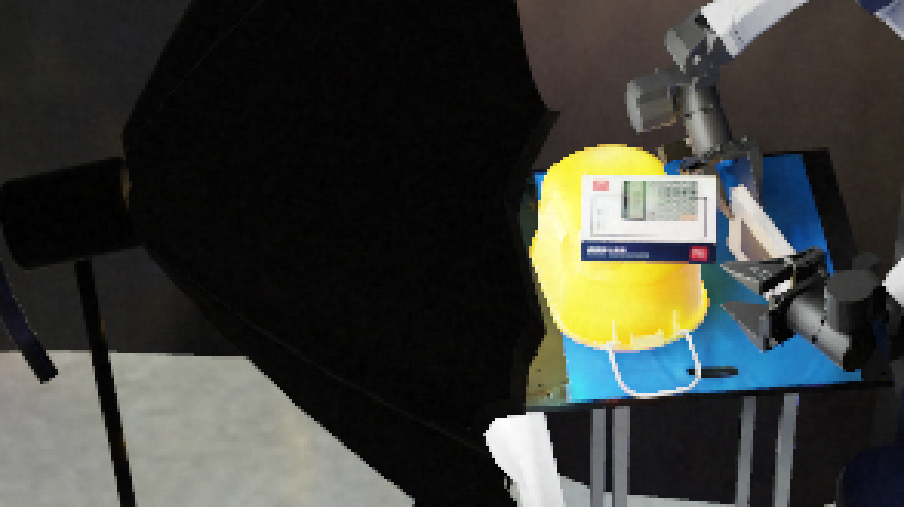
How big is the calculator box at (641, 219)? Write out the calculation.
True span ≈ 17.3 cm
Endpoints: (581, 219), (716, 219)
Span in pixels = 716 - 581 = 135 px
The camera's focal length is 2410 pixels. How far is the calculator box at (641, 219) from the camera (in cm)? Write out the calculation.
Depth = focal length · true span / span in pixels = 2410 · 17.3 / 135 = 308.8 cm
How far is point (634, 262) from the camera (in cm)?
309.6
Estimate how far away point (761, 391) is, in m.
3.133
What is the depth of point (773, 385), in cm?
313.3
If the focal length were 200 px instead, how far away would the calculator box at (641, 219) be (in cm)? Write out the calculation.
Depth = focal length · true span / span in pixels = 200 · 17.3 / 135 = 25.6 cm
